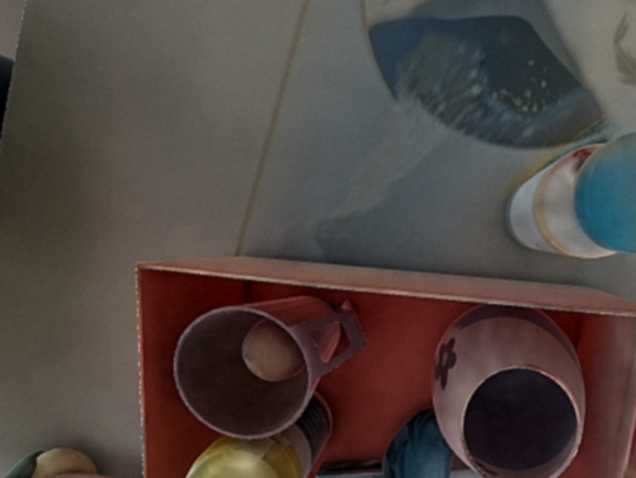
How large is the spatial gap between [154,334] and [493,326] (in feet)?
0.627

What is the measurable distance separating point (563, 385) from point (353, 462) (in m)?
0.202

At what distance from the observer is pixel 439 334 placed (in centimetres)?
27.8

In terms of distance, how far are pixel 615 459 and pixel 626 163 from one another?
0.586 feet

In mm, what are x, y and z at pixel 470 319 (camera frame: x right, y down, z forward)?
(100, 52, 222)

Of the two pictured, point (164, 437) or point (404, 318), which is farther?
point (404, 318)

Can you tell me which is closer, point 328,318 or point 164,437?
point 328,318

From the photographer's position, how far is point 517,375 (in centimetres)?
25.4

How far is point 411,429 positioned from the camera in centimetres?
25.8

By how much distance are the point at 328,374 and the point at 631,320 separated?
0.228m

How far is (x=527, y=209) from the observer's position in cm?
18.8

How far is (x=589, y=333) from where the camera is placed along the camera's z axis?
0.222 m

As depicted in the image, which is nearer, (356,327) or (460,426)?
(460,426)

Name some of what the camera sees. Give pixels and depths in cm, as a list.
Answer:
- mug (212, 334): 24.9 cm

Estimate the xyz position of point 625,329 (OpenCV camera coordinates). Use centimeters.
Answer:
(18.2, 5.2, 17.4)

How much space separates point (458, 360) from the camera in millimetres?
202

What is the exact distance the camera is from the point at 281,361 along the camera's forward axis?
239mm

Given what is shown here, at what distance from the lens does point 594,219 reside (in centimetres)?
11.8
